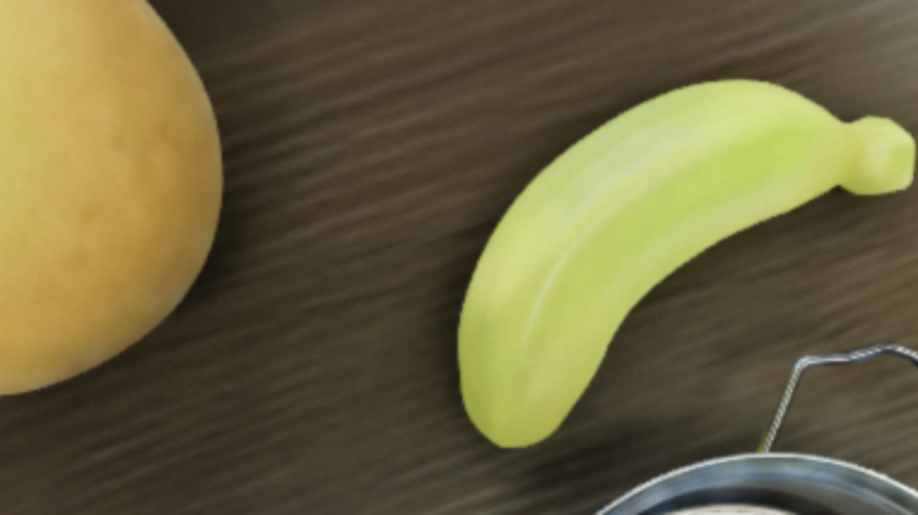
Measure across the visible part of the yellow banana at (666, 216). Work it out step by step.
Real span ≈ 7.7 cm
Opposite edges: (459, 360), (823, 108)
Span in the image = √((823 − 459)² + (360 − 108)²) = 443 px
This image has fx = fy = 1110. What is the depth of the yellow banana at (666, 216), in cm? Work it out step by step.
Distance = focal length × real span ÷ span in the image = 1110 × 7.7 ÷ 443 = 19.3 cm
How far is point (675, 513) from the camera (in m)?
0.21
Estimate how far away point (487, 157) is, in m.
0.21
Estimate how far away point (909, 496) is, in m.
0.19
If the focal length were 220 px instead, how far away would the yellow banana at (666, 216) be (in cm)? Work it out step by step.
Distance = focal length × real span ÷ span in the image = 220 × 7.7 ÷ 443 = 3.8 cm
